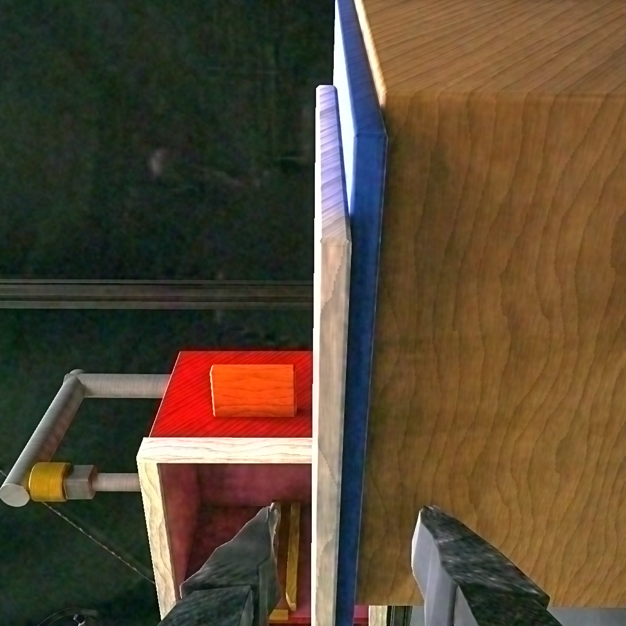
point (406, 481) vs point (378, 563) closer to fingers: point (406, 481)
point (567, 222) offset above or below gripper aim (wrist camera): 62 millimetres up
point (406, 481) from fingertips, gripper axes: 18 millimetres right, 15 millimetres down, 38 millimetres forward
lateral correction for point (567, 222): 46 millimetres right
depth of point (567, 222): 144 millimetres
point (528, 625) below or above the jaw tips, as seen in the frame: below
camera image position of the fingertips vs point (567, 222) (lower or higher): lower
